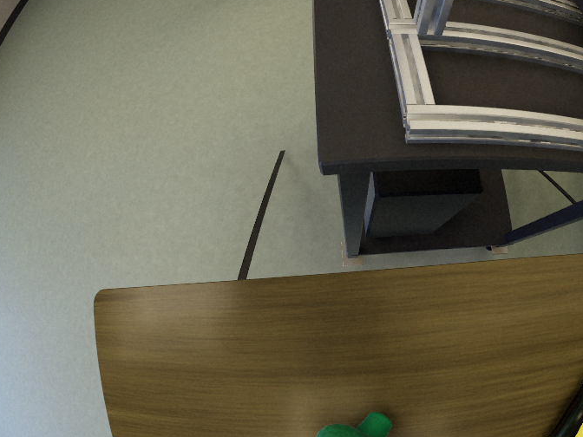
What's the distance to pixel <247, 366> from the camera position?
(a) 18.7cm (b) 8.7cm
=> a
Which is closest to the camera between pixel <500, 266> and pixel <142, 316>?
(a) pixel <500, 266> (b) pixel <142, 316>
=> a
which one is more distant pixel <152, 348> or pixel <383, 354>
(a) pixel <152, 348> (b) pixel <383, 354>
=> a
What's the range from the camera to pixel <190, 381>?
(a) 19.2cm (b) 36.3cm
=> a
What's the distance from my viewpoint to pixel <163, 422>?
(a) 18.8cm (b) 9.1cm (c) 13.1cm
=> a
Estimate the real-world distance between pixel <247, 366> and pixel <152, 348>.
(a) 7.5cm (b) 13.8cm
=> a
